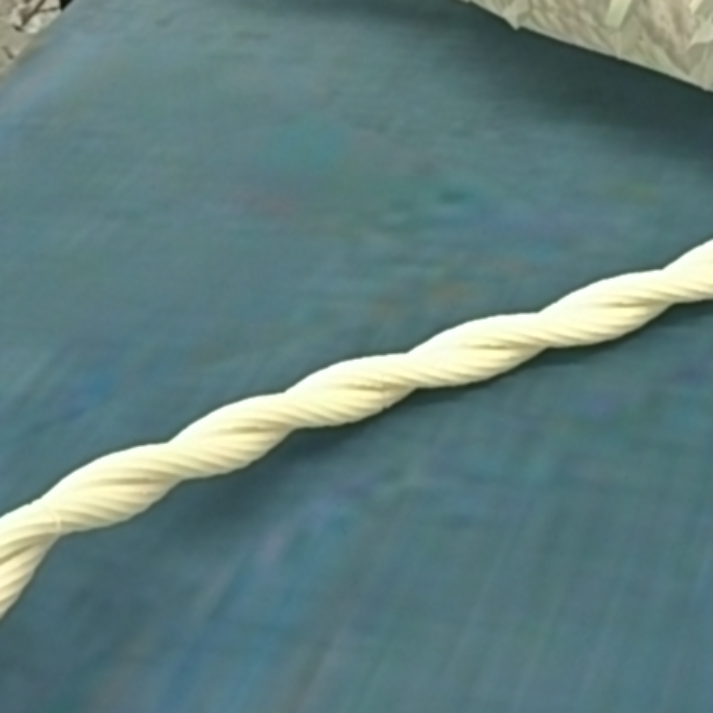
Query: Length of the straight line joining point x=705, y=284 and point x=620, y=293? (in centimeters) No need to be exact. Reply in plain English.
Result: The segment joining point x=705, y=284 and point x=620, y=293 has a length of 1 cm.
Query: Length of the straight line joining point x=136, y=470 and point x=458, y=332? (in centimeters) No need to be exact. Reply in plain English.
Result: The segment joining point x=136, y=470 and point x=458, y=332 has a length of 4 cm.
Query: Length of the straight line joining point x=512, y=340 and point x=133, y=506? (in centimeters) No need to be exact. Reply in plain English.
Result: The segment joining point x=512, y=340 and point x=133, y=506 has a length of 4 cm.
Query: I'd like the distance from the camera to point x=458, y=332. (in centimeters) No need to be exact. Reply in plain English.
Result: Point x=458, y=332 is at a depth of 18 cm.
Query: Is the camera more than 10 cm away from point x=3, y=561? Reply YES or NO.
Result: YES
Query: Along the viewing direction, how far away is point x=133, y=506? (in centimeters) No need to be exact. Reply in plain English.
Result: From the viewpoint of this photo, point x=133, y=506 is 16 cm away.
Query: Find the depth of point x=136, y=470. (in centimeters) No need to be exact. Reply in plain English.
Result: From the lens, point x=136, y=470 is about 16 cm away.
